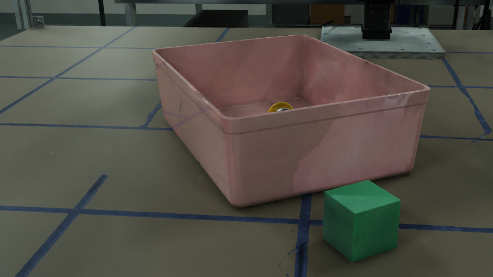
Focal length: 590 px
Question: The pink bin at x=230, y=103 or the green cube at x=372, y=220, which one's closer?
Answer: The green cube

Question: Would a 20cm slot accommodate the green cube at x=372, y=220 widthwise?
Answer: Yes

